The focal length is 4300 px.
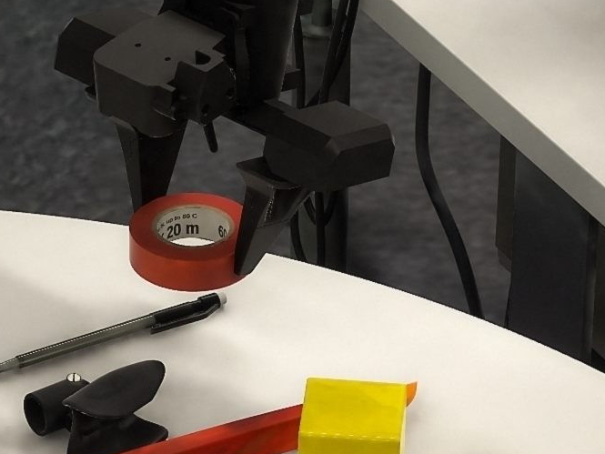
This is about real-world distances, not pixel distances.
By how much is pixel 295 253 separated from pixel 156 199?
39.0 cm

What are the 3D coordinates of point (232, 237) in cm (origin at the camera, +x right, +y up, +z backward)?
(-3.6, -0.6, -221.0)

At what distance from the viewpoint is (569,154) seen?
2347mm

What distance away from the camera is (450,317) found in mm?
2264

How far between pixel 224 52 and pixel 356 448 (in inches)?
8.33

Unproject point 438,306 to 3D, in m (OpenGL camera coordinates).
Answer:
(0.072, -0.042, -2.273)

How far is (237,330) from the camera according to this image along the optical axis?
2250 mm

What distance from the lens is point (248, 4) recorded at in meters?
2.147

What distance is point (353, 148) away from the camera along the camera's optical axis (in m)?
2.133

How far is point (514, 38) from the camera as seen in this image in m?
2.448

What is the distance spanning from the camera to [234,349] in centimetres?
223.5

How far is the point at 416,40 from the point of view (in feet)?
8.096
